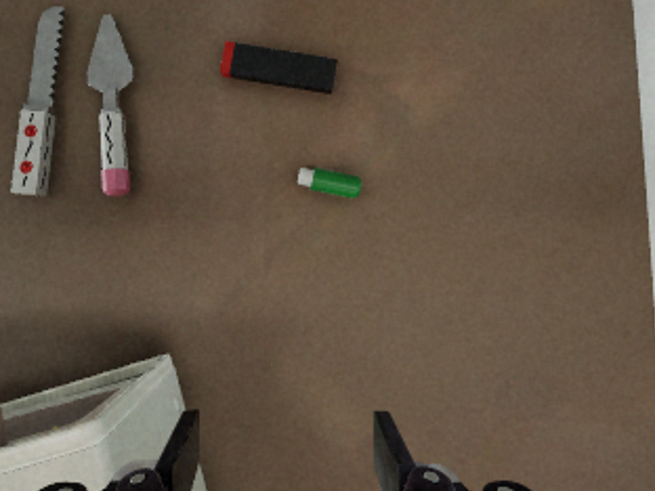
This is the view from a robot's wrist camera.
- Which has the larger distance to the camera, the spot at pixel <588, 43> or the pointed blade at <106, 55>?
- The spot at pixel <588, 43>
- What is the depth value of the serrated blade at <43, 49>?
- 439 millimetres
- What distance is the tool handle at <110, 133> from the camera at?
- 437 millimetres
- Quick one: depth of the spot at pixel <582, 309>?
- 524 millimetres
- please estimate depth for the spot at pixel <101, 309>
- 468 millimetres
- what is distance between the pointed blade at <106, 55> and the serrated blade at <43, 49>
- 81 millimetres
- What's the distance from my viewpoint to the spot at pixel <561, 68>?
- 511 millimetres
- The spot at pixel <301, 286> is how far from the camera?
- 484 millimetres
